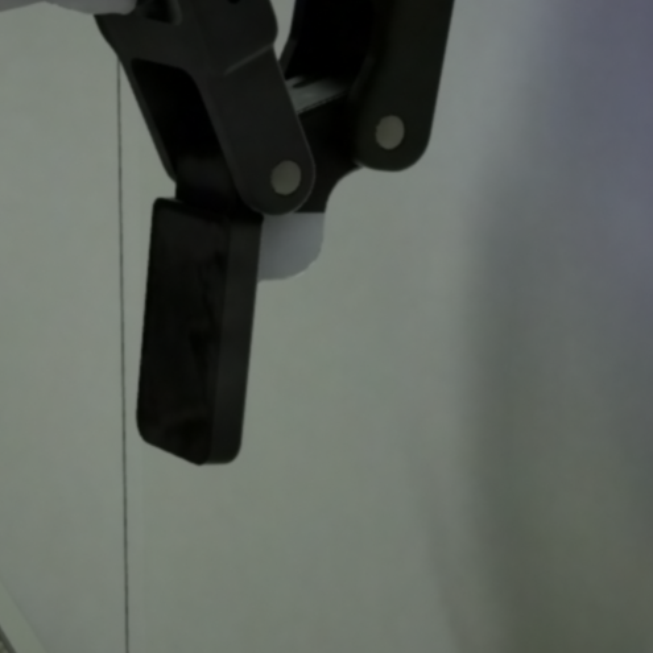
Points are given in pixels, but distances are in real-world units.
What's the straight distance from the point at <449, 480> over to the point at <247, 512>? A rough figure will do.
0.3 m
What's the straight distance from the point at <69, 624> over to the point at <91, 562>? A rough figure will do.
0.1 m
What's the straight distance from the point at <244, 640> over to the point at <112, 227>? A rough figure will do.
0.3 m
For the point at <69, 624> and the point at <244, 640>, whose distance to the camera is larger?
The point at <69, 624>
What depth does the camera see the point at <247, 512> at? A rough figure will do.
1.9 m
